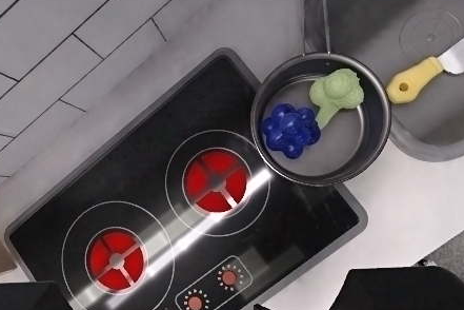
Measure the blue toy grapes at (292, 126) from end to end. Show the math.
Real span ≈ 4.3 cm
Edges: (268, 147), (313, 110)
Span in the image = √((313 - 268)² + (147 - 110)²) = 58 px
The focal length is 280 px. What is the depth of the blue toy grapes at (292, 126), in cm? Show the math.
Distance = focal length · real span / span in the image = 280 · 4.3 / 58 = 20.8 cm
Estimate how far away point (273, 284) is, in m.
0.229
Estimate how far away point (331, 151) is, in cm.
22.4
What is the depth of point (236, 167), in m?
0.235
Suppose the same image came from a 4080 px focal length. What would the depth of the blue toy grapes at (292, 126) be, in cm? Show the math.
Distance = focal length · real span / span in the image = 4080 · 4.3 / 58 = 302.5 cm
